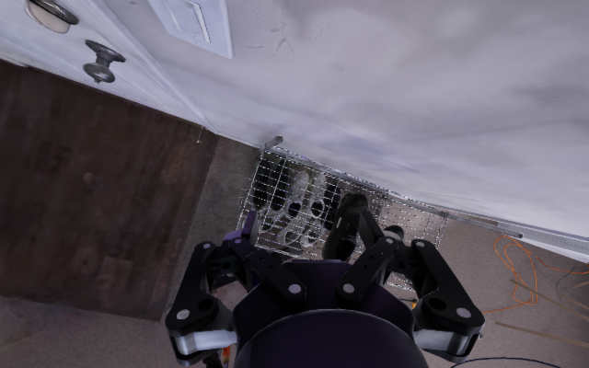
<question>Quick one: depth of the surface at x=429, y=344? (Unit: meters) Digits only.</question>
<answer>0.108</answer>
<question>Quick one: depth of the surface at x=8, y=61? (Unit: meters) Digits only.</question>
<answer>1.184</answer>
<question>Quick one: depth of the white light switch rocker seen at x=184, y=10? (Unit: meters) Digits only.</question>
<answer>0.208</answer>
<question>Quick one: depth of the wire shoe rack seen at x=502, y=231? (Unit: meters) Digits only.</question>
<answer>0.857</answer>
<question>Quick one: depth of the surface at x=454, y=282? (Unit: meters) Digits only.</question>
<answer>0.119</answer>
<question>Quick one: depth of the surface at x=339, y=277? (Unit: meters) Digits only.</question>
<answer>0.126</answer>
